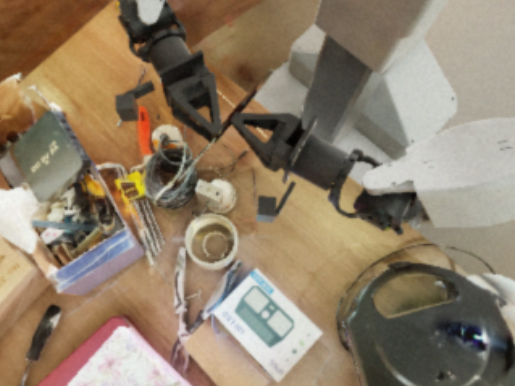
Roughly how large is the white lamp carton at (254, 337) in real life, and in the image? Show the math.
Real span ≈ 17.2 cm
Opposite edges: (213, 379), (290, 302)
Span in pixels = √((290 - 213)² + (379 - 302)²) = 109 px
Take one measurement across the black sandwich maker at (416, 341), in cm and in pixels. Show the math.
Real span ≈ 23.8 cm
Opposite edges: (350, 353), (508, 325)
Span in pixels = √((508 - 350)² + (353 - 325)²) = 160 px
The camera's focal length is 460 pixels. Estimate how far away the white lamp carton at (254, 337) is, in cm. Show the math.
Depth = focal length × real span / span in pixels = 460 × 17.2 / 109 = 72.6 cm
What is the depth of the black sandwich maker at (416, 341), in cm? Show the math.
Depth = focal length × real span / span in pixels = 460 × 23.8 / 160 = 68.4 cm
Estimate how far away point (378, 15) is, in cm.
73.4
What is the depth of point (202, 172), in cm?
84.6
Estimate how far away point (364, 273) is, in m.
0.77
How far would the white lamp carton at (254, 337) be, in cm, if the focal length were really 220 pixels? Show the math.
Depth = focal length × real span / span in pixels = 220 × 17.2 / 109 = 34.7 cm
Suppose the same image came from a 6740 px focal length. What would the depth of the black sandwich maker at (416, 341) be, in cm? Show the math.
Depth = focal length × real span / span in pixels = 6740 × 23.8 / 160 = 1002.6 cm
